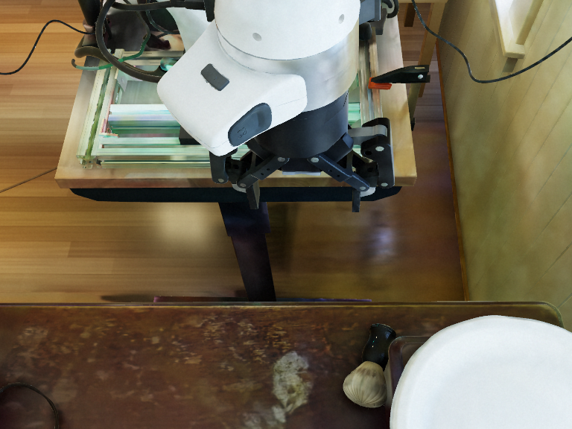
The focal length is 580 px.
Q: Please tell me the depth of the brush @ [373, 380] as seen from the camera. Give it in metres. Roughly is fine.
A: Roughly 0.71 m
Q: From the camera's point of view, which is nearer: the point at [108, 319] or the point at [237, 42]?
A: The point at [237, 42]
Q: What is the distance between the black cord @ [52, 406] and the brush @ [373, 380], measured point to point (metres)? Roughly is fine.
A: Roughly 0.41 m
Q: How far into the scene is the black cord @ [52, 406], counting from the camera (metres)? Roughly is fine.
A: Roughly 0.76 m
